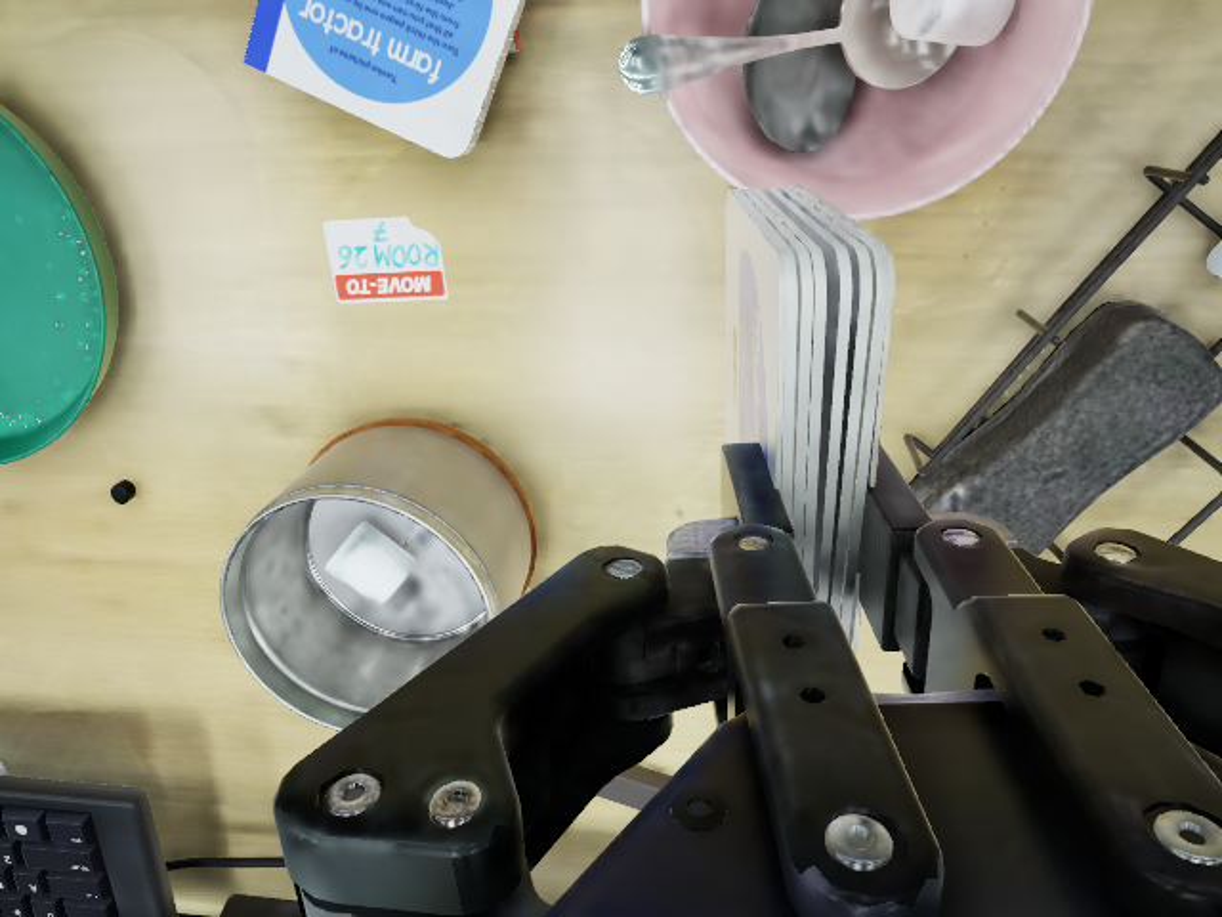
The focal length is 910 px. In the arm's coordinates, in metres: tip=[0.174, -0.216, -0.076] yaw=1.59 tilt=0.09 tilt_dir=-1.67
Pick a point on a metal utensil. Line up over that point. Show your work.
Metal utensil: pixel (883, 44)
Where the gripper would land: (795, 473)
Offset right in the image ≈ 0.042 m
Offset up in the image ≈ 0.080 m
Image right, in the arm's axes = (cos(yaw), sin(yaw)) = (cos(1.59), sin(1.59)) = (-0.019, 1.000)
Image up, in the arm's axes = (-sin(yaw), cos(yaw)) = (-1.000, -0.019)
Move = offset right × image right + offset up × image up = 0.042 × (-0.019, 1.000) + 0.080 × (-1.000, -0.019) = (-0.081, 0.040) m
New position = tip + move = (0.174, -0.216) + (-0.081, 0.040) = (0.093, -0.176) m
Distance to move = √((-0.081)² + 0.040²) = 0.090 m
Lined up to begin with (within 0.02 m)? 0.090 ≥ 0.02, so no
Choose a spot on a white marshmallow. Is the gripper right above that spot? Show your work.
White marshmallow: pixel (382, 558)
Where the gripper would land: (795, 473)
Offset right in the image ≈ -0.163 m
Offset up in the image ≈ -0.115 m
Image right, in the arm's axes = (cos(yaw), sin(yaw)) = (cos(1.59), sin(1.59)) = (-0.019, 1.000)
Image up, in the arm's axes = (-sin(yaw), cos(yaw)) = (-1.000, -0.019)
Move = offset right × image right + offset up × image up = -0.163 × (-0.019, 1.000) + (-0.115) × (-1.000, -0.019) = (0.118, -0.161) m
New position = tip + move = (0.174, -0.216) + (0.118, -0.161) = (0.292, -0.377) m
Distance to move = √(0.118² + (-0.161)²) = 0.200 m
Lined up (within 0.02 m)? 0.200 ≥ 0.02, so no
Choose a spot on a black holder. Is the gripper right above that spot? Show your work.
Black holder: pixel (1028, 356)
Where the gripper would land: (795, 473)
Offset right in the image ≈ 0.094 m
Offset up in the image ≈ -0.026 m, ignoring height (the point only appears above the landing spot because of the viewpoint)
Image right, in the arm's axes = (cos(yaw), sin(yaw)) = (cos(1.59), sin(1.59)) = (-0.019, 1.000)
Image up, in the arm's axes = (-sin(yaw), cos(yaw)) = (-1.000, -0.019)
Move = offset right × image right + offset up × image up = 0.094 × (-0.019, 1.000) + (-0.026) × (-1.000, -0.019) = (0.024, 0.094) m
New position = tip + move = (0.174, -0.216) + (0.024, 0.094) = (0.198, -0.122) m
Distance to move = √(0.024² + 0.094²) = 0.097 m
Lined up (within 0.02 m)? 0.097 ≥ 0.02, so no
